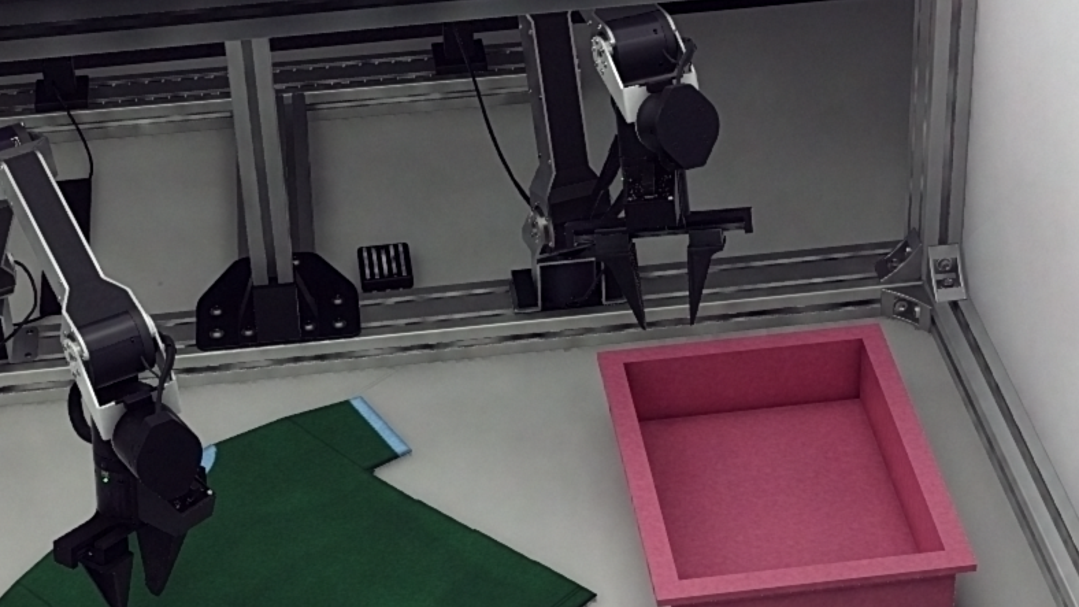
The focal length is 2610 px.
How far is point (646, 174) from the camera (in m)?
2.247
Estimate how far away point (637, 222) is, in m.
2.241
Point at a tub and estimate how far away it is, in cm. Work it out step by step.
Position in the image: (759, 546)
Opposite edges: (632, 503), (937, 468)
Apparent size = √((937 - 632)² + (503 - 468)²) = 307 px
Physical size ≈ 27.6 cm
Depth = focal length × physical size / apparent size = 2610 × 27.6 / 307 = 234.6 cm
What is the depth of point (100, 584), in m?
2.207
